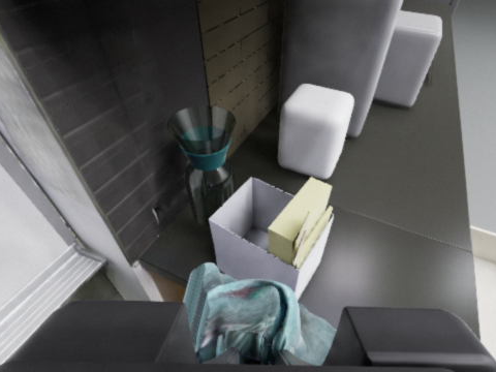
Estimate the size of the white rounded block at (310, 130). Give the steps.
Real span ≈ 21.6 cm
Endpoints: (300, 172), (322, 86)
Span in pixels = sqrt((322 - 300)^2 + (172 - 86)^2) = 89 px
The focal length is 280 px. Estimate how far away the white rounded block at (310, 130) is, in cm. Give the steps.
Distance from the camera = focal length * real span / span in pixels = 280 * 21.6 / 89 = 68.0 cm
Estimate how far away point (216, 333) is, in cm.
15.5
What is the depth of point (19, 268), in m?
0.486
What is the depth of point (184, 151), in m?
0.491
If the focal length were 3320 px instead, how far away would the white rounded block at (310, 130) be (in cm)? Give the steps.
Distance from the camera = focal length * real span / span in pixels = 3320 * 21.6 / 89 = 805.8 cm
